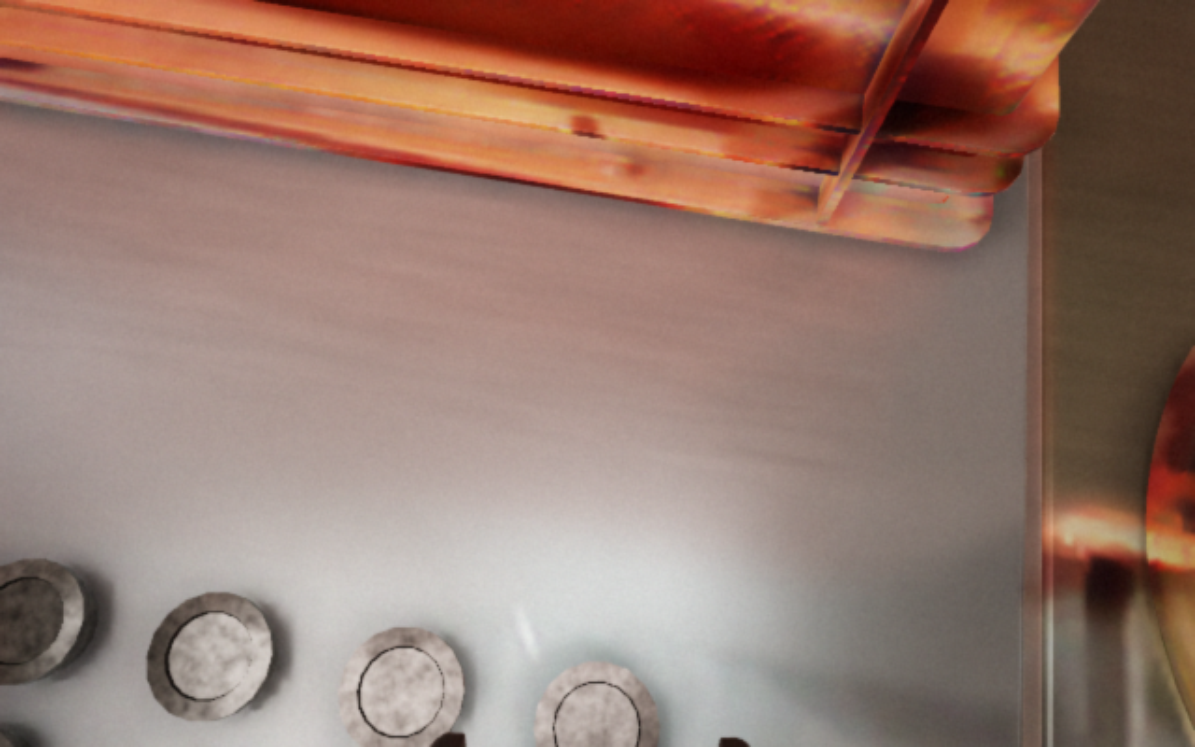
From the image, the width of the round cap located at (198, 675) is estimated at 2.5 centimetres.
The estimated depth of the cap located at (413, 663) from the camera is 16.6 centimetres.
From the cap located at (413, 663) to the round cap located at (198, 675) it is 4.1 centimetres.
